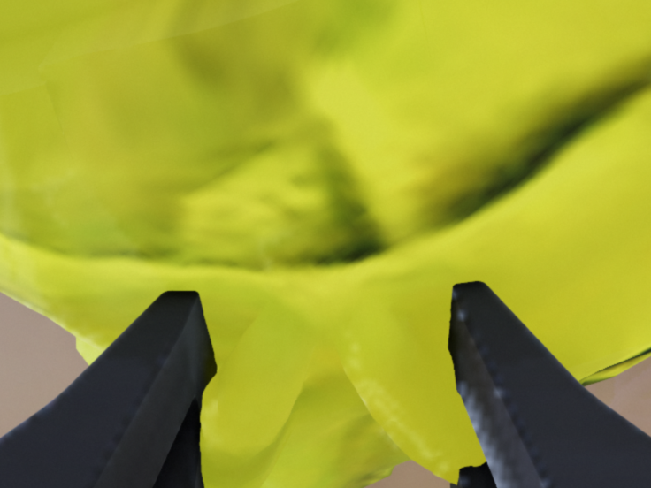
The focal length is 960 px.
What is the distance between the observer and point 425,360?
0.335 ft

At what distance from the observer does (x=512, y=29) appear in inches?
3.40

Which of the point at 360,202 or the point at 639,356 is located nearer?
the point at 360,202

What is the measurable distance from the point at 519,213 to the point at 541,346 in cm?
1.9

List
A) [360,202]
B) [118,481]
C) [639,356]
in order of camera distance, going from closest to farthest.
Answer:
[118,481] → [360,202] → [639,356]

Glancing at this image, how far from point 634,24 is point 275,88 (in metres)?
0.034

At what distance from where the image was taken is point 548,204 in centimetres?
10.2

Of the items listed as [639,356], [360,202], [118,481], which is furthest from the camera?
[639,356]

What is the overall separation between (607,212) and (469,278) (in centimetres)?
1.7

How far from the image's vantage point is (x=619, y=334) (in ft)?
0.384

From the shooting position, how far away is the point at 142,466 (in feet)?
0.262

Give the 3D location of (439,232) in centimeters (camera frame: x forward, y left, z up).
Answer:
(9.9, -1.2, 0.1)

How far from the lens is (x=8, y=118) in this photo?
8.4 centimetres

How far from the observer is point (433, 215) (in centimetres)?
9.7

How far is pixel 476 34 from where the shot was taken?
0.086 meters

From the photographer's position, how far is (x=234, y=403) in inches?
4.02

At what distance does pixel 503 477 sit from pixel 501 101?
0.035 m

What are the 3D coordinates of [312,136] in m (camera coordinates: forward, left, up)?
(0.087, 0.001, 0.010)

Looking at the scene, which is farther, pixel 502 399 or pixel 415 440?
pixel 415 440

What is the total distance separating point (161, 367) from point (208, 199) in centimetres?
1.7

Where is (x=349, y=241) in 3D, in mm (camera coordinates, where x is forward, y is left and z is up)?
(97, -2, 0)

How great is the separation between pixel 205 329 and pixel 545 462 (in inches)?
2.03
